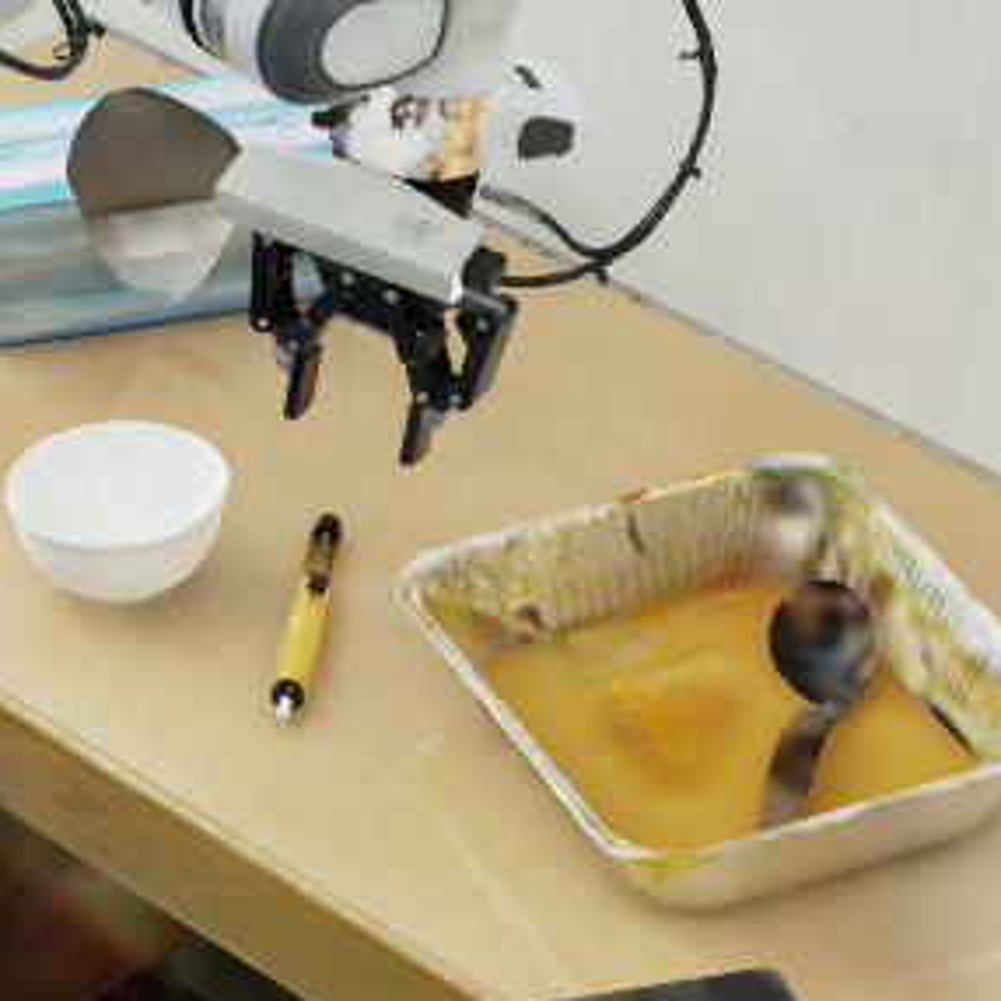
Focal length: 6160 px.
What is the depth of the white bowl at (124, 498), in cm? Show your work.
Real size ≈ 12.4 cm
Opposite edges: (28, 553), (220, 457)
Size in pixels = √((220 − 28)² + (553 − 457)²) = 215 px
Distance from the camera = focal length × real size / size in pixels = 6160 × 12.4 / 215 = 355.3 cm
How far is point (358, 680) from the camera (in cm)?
340.0
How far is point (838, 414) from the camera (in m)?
3.572
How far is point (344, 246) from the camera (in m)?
3.017
